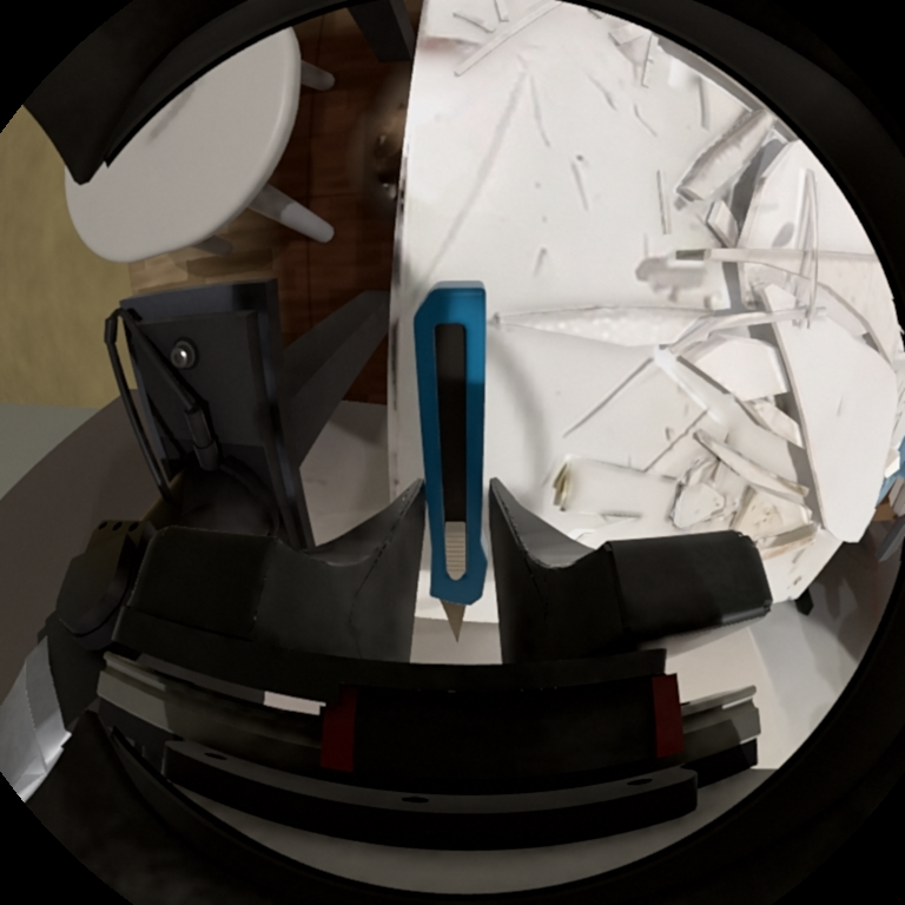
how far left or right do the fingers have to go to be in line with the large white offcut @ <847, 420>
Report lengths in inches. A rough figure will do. Probably 10in right.
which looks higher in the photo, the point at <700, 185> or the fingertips The point at <700, 185> is higher in the photo.
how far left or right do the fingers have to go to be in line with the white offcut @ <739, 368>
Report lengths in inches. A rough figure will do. Probably 5in right.
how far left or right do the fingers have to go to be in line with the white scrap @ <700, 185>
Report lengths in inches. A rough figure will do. Probably 4in right.
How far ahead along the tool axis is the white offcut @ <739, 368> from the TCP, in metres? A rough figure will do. Roughly 0.04m ahead of the tips.
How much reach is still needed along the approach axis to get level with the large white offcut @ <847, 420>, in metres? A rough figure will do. That'd be 0.03m.
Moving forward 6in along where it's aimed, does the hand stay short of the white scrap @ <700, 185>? no
